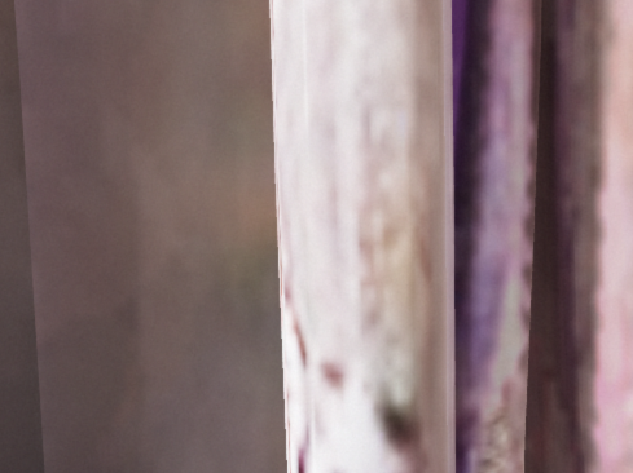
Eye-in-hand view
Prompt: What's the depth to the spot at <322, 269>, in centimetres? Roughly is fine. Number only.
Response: 7

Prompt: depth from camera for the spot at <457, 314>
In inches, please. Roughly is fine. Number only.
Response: 6

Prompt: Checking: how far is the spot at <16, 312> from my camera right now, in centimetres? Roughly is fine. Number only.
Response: 51

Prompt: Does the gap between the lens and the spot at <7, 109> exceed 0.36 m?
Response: Yes

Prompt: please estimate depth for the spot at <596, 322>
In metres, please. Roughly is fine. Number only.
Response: 0.13

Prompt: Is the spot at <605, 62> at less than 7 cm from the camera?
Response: No

